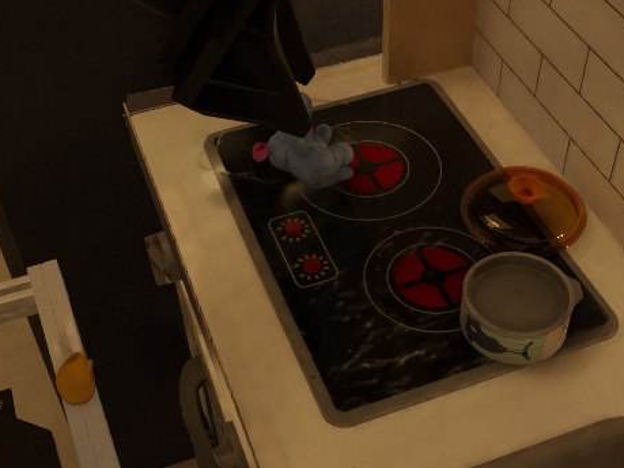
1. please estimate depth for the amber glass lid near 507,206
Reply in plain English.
Estimated at 625 mm.
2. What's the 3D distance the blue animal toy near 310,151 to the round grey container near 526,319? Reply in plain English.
Straight line: 193 mm.
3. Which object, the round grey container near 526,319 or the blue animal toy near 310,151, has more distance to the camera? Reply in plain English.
The blue animal toy, it's more distant.
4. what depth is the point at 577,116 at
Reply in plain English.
Roughly 634 mm from the viewpoint.
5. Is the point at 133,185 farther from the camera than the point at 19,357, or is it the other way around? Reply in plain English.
The point at 19,357, I'd say.
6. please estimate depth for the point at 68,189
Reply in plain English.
Close to 950 mm.
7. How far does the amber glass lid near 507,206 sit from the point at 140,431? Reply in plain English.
That's roughly 745 mm.
